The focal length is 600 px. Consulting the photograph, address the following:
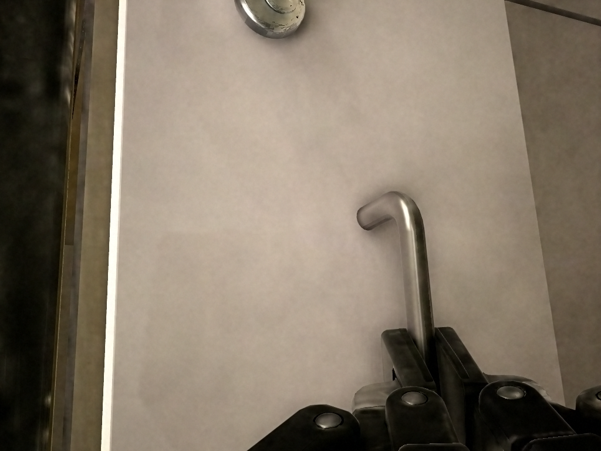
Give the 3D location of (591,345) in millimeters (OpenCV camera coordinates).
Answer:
(140, 58, 289)

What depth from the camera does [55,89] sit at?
0.20m

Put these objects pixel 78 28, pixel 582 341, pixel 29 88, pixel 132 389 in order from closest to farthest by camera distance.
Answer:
pixel 132 389
pixel 29 88
pixel 582 341
pixel 78 28

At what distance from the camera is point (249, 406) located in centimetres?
16.4

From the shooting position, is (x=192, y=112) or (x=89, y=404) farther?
(x=89, y=404)

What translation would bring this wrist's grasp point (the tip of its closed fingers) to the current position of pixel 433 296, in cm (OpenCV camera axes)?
(1.1, -1.4, 2.8)

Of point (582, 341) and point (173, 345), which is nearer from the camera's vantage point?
point (173, 345)

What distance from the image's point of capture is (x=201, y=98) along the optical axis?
7.11 inches

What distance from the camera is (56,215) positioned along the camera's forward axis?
194 mm

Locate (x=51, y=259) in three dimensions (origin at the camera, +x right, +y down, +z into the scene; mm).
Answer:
(-79, 11, 190)

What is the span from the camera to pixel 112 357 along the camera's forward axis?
15.3cm

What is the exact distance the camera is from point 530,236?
224mm

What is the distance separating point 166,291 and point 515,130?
15.1 cm

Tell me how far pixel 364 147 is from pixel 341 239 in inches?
1.35

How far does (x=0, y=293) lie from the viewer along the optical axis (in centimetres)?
18.2

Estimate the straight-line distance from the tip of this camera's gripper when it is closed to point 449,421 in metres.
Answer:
0.06

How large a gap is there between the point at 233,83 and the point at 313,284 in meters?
0.07

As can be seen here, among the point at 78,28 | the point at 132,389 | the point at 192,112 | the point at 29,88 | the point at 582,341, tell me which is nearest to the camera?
the point at 132,389

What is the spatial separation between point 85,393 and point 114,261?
0.07 metres

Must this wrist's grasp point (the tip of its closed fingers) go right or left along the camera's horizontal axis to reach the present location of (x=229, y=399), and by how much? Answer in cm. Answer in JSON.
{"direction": "left", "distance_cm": 5.2}

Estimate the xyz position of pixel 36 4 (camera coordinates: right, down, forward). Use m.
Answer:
(-0.092, -0.076, 0.209)

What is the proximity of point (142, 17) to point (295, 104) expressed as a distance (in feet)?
0.17

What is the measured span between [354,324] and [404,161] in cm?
6.1

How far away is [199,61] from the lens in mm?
184

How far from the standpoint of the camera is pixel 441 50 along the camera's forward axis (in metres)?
0.23

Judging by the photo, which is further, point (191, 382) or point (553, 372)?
point (553, 372)

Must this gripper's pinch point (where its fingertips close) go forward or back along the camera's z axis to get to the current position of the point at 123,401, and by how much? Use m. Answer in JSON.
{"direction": "back", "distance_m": 0.018}
